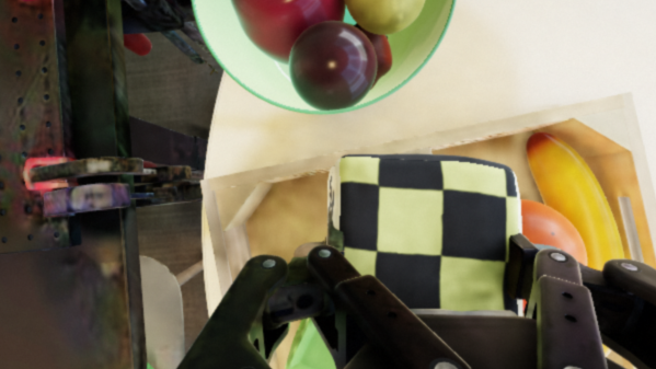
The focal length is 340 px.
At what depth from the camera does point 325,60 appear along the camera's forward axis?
7.48 inches

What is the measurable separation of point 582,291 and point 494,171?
5.5 centimetres

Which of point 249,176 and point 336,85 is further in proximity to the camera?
point 249,176

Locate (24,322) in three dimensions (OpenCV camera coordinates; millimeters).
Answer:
(-288, 131, 324)

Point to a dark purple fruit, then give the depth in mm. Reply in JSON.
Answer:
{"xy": [329, 80], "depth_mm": 194}

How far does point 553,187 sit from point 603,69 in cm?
11.2

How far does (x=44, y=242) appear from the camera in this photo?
311mm

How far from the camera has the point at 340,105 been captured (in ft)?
0.680

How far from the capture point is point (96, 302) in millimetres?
320

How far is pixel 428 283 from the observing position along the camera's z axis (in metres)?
0.135

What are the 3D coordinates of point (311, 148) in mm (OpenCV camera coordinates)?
(-13, -30, 277)

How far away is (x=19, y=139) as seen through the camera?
0.314m

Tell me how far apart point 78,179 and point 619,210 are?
0.444 m

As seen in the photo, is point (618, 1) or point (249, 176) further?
point (618, 1)

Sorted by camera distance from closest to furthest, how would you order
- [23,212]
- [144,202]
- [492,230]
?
[492,230] → [23,212] → [144,202]

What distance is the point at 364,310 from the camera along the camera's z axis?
8.5cm

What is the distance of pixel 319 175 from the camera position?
0.890 ft

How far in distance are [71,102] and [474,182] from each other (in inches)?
14.42
